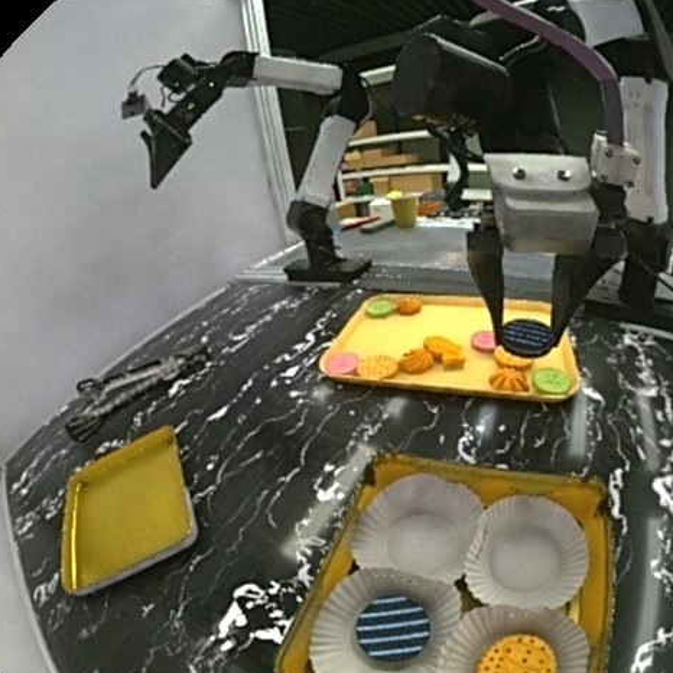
Input: How far into the scene is the square box lid at (130, 520), counting from the camera in centimetres? Digits only.
Output: 26.8
Input: Roughly how much farther back than the paper cup at (550, 563) is the black round cookie at (537, 337) in centimetres? Digits only.
Output: 7.4
Input: I need to know: is the spot at pixel (223, 558) over 44 centimeters from the camera? Yes or no?
Output: no
Input: Depth estimate for the spot at pixel (234, 325), please. Give it in centimetres. Digits only.
Output: 61.5
Input: Tell me if the spot at pixel (350, 644) is nearer to the camera than 27 centimeters. Yes or no?
Output: yes
Input: Now determine: the spot at pixel (28, 351) or the spot at pixel (132, 656), which is farther from the camera?
Output: spot at pixel (28, 351)
Input: Estimate depth: the spot at pixel (399, 641). Give it in centimetres. Digits only.
Output: 13.6
